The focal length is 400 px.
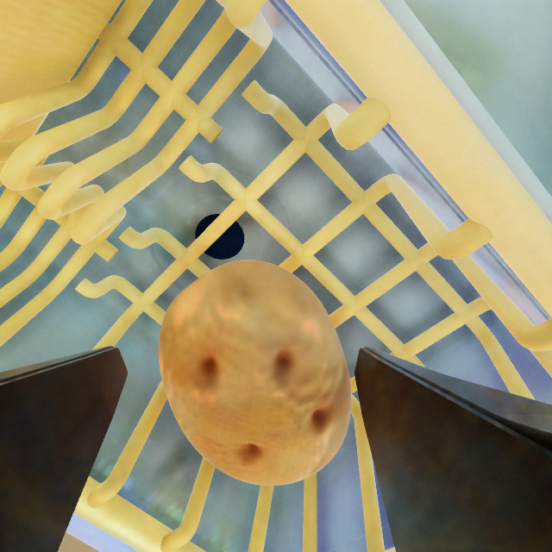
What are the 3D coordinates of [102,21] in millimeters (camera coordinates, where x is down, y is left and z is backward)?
(-55, 37, -85)

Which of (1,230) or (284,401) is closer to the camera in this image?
(284,401)

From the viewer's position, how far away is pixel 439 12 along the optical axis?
3.99 inches

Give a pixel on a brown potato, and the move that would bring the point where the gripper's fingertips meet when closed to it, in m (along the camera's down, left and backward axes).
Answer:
(284, 389), offset (0.007, -0.012, 0.006)

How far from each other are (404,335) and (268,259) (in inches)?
2.20

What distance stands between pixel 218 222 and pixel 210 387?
0.157 feet

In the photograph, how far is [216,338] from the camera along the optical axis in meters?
0.102

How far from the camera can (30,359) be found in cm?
12.1

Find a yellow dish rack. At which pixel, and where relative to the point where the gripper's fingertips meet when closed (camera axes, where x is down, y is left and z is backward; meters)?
(524,244), offset (-0.028, -0.047, 0.050)

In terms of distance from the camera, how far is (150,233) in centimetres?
11.8

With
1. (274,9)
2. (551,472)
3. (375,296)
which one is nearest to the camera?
(551,472)

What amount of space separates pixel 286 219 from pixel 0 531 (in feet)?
0.324

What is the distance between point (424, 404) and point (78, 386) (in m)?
0.070

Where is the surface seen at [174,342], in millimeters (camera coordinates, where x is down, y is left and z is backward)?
(18, 27, -106)

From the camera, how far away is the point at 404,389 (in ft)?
0.234

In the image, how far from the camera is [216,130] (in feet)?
0.313

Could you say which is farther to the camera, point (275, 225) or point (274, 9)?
point (275, 225)

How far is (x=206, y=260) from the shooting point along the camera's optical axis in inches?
5.42

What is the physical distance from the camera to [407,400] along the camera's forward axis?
7.0 cm
